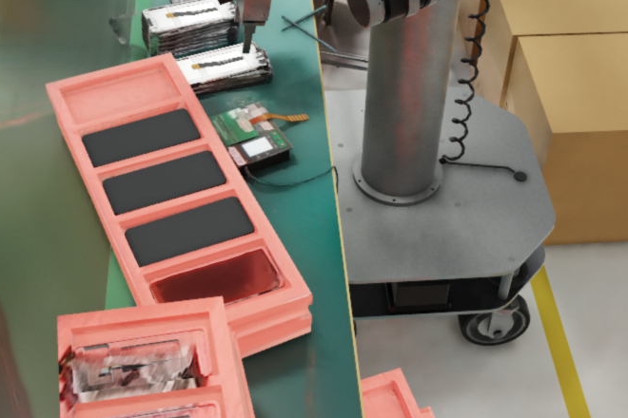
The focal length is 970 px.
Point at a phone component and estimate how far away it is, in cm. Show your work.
Location: (167, 351)
Edge pixels: (73, 368), (210, 350)
Apparent size = √((210 - 73)² + (368 - 350)²) = 138 px
True size ≈ 15.2 cm
Depth = focal length × true size / apparent size = 970 × 15.2 / 138 = 106.8 cm
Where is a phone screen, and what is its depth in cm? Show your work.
Location: (97, 146)
Edge pixels: (86, 152), (193, 122)
Apparent size = √((193 - 86)² + (152 - 122)²) = 111 px
True size ≈ 16.6 cm
Depth = focal length × true size / apparent size = 970 × 16.6 / 111 = 145.1 cm
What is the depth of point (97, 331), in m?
1.116
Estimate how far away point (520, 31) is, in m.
2.425
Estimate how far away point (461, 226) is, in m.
1.989
